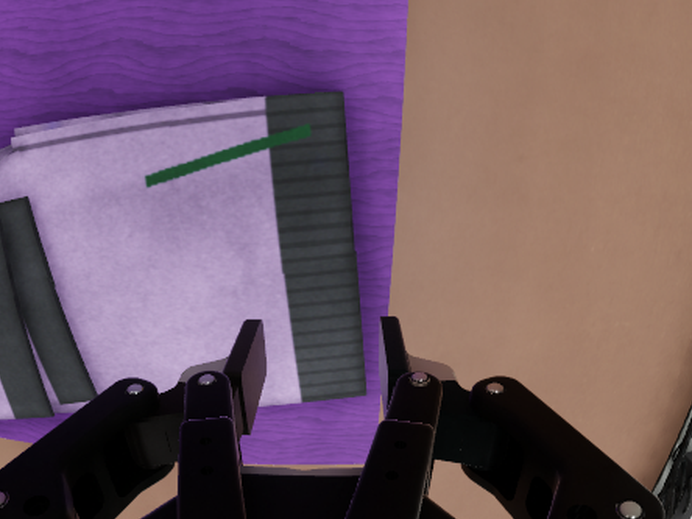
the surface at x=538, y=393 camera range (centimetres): 36
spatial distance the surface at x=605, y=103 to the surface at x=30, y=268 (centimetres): 35
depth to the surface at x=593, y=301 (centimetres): 34
